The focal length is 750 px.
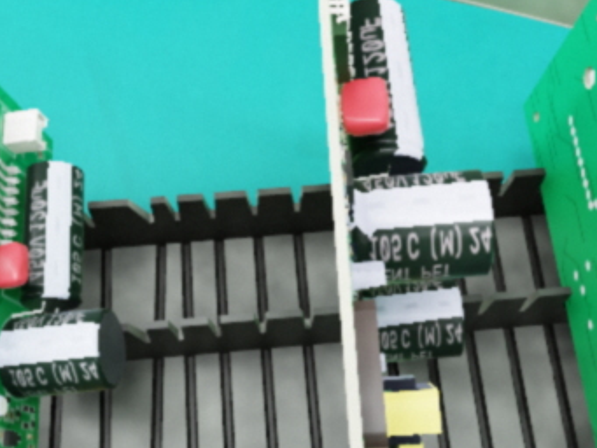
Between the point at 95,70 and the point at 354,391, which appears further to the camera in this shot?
the point at 95,70

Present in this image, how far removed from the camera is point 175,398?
22.7 cm

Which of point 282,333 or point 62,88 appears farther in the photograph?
point 62,88

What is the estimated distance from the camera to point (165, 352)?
227 millimetres

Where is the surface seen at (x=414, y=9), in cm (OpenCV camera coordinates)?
(4.5, -8.3, 29.5)

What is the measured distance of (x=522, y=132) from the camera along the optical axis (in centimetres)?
27.3

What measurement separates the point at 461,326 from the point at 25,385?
0.111 m

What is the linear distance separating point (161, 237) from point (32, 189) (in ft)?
0.152

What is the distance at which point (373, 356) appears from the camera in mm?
102

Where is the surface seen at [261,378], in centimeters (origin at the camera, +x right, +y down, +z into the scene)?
(-1.1, 4.8, 22.9)

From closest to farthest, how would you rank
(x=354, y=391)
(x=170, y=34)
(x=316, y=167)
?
(x=354, y=391) → (x=316, y=167) → (x=170, y=34)

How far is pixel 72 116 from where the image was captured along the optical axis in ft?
0.907

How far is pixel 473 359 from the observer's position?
0.233 m

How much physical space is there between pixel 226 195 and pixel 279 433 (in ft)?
0.239

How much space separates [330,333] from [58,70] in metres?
0.146

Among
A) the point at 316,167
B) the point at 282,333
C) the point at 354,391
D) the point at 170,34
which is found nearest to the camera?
the point at 354,391

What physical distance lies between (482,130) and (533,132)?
0.128 ft

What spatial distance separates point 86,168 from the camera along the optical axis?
268 mm

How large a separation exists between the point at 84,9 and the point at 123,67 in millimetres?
31

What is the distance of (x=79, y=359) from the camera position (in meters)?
0.185

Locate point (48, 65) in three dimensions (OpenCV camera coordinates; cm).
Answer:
(-9.3, -5.8, 28.5)

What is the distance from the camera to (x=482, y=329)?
0.769 ft
